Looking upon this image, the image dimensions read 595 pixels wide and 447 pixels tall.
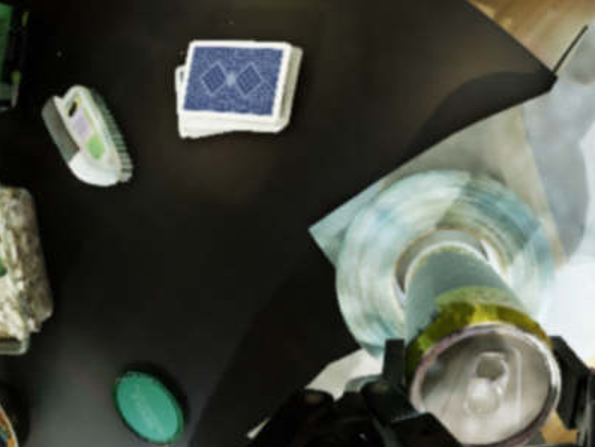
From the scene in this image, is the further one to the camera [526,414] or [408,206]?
[408,206]

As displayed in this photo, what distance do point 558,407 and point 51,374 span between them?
53.0 centimetres

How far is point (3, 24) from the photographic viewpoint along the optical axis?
0.349 meters

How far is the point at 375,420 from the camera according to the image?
0.321 feet

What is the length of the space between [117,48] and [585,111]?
0.414 m

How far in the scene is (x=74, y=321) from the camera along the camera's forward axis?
0.415 metres

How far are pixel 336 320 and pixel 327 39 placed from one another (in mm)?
229

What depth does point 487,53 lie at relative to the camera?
0.285 meters

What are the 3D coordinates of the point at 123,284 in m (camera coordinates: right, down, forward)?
(-0.174, 0.054, 0.389)

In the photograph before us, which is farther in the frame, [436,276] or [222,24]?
[222,24]

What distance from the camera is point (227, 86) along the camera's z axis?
1.047 feet

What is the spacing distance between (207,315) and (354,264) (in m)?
0.160

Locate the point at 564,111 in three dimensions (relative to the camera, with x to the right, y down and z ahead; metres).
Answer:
(0.196, -0.092, 0.264)

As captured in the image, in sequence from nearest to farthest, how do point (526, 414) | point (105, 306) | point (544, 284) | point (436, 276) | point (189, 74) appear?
point (526, 414) < point (436, 276) < point (544, 284) < point (189, 74) < point (105, 306)

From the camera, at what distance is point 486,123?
0.281 m

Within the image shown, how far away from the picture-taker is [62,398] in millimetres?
442

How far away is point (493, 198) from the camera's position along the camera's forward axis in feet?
0.827
